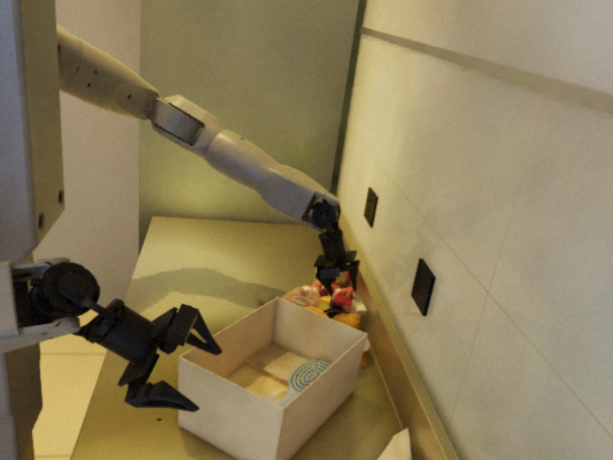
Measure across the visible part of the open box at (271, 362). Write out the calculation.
Actual span: about 32.7 cm
Endpoints: (222, 450), (303, 308)
Span in the image = sqrt((303 - 222)^2 + (450 - 308)^2) = 163 px
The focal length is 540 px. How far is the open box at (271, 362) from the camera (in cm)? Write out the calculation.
Distance from the camera = focal length * actual span / span in the image = 540 * 32.7 / 163 = 108.3 cm
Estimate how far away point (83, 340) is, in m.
2.480
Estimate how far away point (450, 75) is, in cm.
103.1
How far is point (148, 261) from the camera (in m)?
1.519
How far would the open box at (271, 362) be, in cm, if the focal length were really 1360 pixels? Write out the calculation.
Distance from the camera = focal length * actual span / span in the image = 1360 * 32.7 / 163 = 272.8 cm
